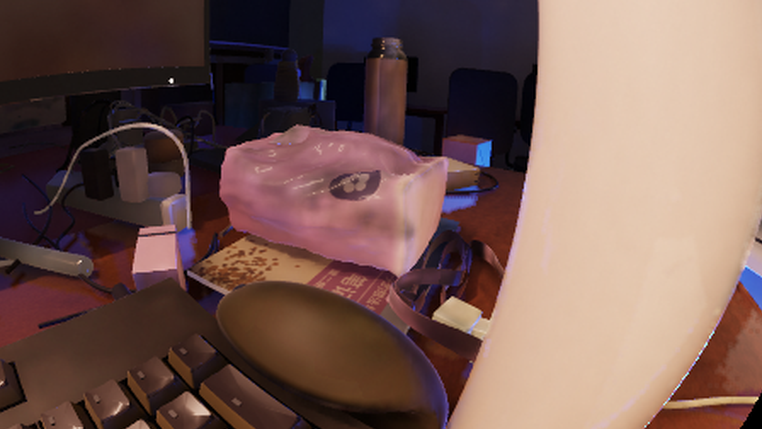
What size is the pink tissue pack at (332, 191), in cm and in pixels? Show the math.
Real span ≈ 15.2 cm
Endpoints: (223, 163), (440, 220)
Span in pixels = √((440 − 223)² + (220 − 163)²) = 224 px
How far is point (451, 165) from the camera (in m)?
0.441
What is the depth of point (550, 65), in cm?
5.5
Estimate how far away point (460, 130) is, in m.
1.822
